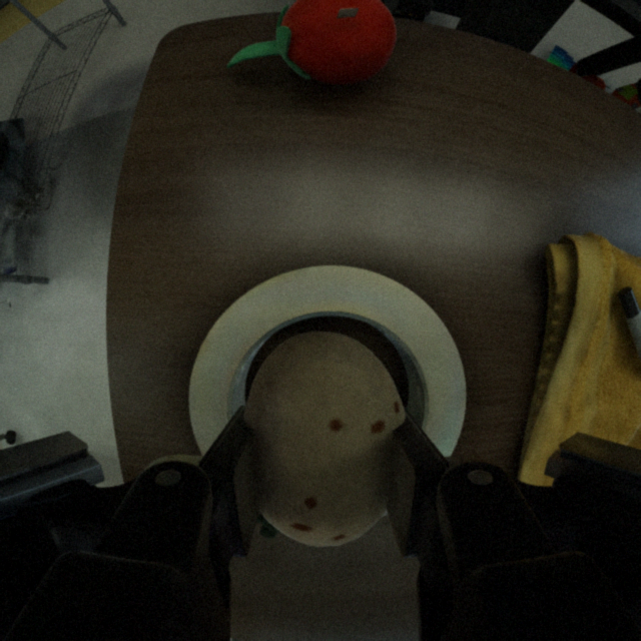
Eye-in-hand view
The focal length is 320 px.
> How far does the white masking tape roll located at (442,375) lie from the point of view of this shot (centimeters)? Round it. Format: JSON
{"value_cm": 12}
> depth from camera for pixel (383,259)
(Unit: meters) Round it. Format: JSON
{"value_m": 0.14}
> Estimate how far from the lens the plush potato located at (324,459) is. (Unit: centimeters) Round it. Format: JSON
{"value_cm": 6}
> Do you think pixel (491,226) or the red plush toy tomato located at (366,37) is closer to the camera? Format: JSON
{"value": "red plush toy tomato located at (366,37)"}
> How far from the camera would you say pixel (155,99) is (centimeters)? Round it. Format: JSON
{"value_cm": 13}
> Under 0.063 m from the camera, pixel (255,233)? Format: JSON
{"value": false}
